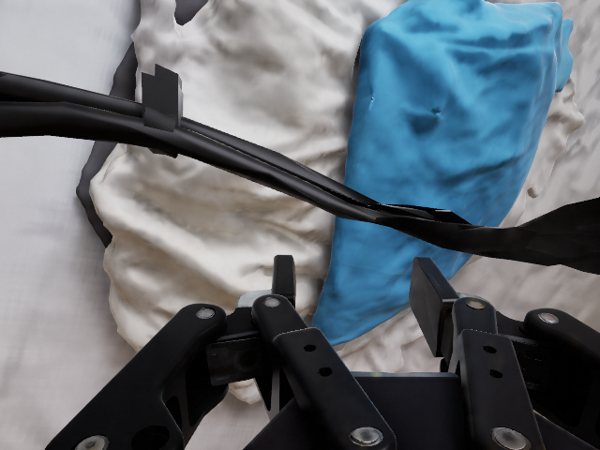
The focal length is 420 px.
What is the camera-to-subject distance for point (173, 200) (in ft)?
0.917

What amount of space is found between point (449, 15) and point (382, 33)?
2.01 inches

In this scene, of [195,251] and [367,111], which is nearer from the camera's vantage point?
[367,111]

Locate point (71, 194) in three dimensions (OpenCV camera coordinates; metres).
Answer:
(-0.167, -0.022, 0.305)

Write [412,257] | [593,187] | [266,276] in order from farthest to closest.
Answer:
[593,187]
[412,257]
[266,276]

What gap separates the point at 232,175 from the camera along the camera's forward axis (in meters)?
0.270

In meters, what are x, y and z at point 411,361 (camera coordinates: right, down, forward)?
(0.138, 0.169, 0.518)

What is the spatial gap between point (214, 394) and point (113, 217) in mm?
184

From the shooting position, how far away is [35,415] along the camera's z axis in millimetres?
349

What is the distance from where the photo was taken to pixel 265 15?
9.83 inches

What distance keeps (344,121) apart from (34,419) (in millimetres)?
351

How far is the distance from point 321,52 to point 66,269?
0.807 feet

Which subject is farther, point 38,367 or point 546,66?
point 38,367

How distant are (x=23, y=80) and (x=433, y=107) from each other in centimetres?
24.3

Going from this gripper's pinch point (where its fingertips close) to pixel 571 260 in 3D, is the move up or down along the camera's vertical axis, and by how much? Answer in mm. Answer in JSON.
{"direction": "up", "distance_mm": 17}

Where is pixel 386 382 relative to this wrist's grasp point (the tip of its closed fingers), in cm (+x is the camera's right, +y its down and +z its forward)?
(-0.1, 1.6, -7.9)

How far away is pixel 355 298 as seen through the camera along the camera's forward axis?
1.152 ft

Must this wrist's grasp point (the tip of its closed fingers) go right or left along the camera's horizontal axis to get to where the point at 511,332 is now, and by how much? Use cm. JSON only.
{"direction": "right", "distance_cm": 4.1}

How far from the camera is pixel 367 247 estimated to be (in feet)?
1.069

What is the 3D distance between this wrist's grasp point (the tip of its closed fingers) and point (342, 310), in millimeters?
188

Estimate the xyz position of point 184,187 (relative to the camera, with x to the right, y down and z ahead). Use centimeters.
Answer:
(-7.5, -2.5, 27.2)

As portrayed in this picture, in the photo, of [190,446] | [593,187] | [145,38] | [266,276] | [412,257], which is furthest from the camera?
[593,187]

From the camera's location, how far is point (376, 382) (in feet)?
0.317

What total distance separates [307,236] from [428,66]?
14.7 centimetres

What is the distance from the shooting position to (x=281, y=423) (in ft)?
0.275

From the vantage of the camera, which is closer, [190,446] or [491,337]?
[491,337]

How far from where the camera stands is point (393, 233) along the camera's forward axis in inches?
13.03
